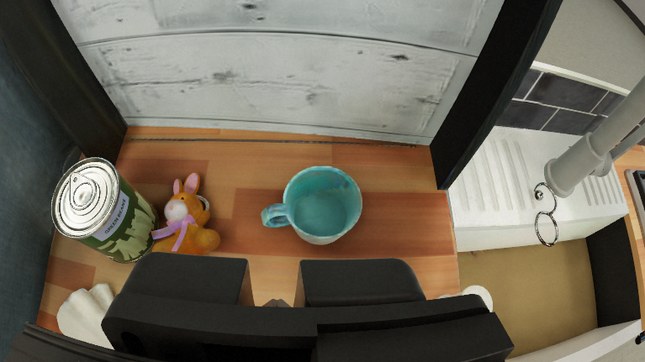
**Question:** Q: in the tool frame, how should the end effector translate to align with the can at (122, 227) in inches? Reply in plain English.
**Answer:** 4.6 inches left and 0.2 inches up.

**Question:** Is the target, the orange toy at (182, 213), left or right of where the fingers are? Reply in plain English.
**Answer:** Left!

**Question:** Relative to my fingertips, how far to the side is the tap spout at (615, 123) in inches? Reply in plain English.
**Answer:** Approximately 12.0 inches right.

**Question:** Would a 8 inches advance of the TCP along its approach vector fall short of the teal mug at (330, 196)?
**Answer:** no

**Question:** how much distance between gripper fingers and the surface at (584, 138)
Answer in inches. Reply in plain English.
**Answer:** Estimated at 12.9 inches.

**Question:** how much further forward from the jaw tips to the orange toy at (182, 213)
Answer in inches. Reply in plain English.
**Answer:** 3.4 inches ahead.

